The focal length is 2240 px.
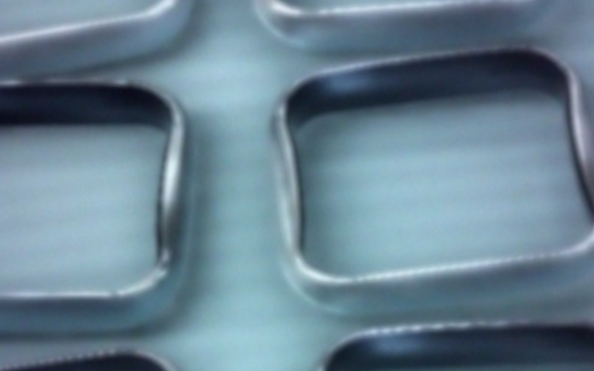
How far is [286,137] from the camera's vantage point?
31.0 centimetres

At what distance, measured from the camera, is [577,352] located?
29.1 centimetres

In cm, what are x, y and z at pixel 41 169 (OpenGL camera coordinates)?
(-3.7, 0.2, -32.2)

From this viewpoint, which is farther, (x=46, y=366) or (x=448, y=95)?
(x=448, y=95)

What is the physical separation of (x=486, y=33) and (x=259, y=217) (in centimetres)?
4.3

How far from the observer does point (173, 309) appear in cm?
30.6

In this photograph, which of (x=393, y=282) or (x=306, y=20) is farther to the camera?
(x=306, y=20)

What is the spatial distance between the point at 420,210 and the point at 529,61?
2.6 centimetres

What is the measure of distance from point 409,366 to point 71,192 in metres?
0.058

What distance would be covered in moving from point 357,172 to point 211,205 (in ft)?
0.070

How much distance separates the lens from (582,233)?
310 millimetres

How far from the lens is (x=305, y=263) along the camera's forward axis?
0.973ft

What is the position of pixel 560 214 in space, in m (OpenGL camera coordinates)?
(0.037, -0.004, -0.312)

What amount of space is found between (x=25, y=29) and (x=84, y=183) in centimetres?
3.1

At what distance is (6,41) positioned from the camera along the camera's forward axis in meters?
0.323

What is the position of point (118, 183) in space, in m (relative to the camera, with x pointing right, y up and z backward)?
(-0.025, 0.000, -0.319)

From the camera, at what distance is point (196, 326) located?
304mm

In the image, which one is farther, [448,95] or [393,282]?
[448,95]

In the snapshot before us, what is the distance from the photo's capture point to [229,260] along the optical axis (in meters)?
0.310

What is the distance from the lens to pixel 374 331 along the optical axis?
0.289m

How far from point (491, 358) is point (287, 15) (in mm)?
62
